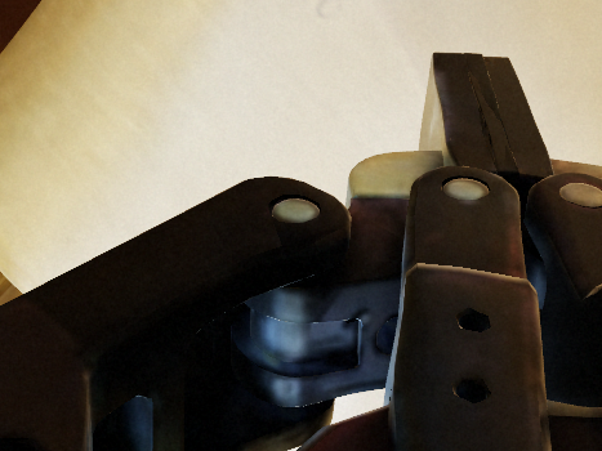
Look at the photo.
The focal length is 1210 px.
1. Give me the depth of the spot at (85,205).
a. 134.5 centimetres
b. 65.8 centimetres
b
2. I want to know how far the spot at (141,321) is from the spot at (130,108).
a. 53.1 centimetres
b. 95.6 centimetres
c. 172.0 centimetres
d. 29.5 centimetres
a
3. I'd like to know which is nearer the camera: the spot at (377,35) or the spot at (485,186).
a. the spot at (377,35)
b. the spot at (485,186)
b
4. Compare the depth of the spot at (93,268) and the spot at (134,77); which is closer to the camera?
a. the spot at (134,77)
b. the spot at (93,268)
b
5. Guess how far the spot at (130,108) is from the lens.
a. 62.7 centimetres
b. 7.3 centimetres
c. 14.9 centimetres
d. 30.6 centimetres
a
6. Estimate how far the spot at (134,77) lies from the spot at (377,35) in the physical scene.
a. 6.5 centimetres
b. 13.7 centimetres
b
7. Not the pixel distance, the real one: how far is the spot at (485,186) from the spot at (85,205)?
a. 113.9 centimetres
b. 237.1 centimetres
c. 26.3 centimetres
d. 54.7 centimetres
d
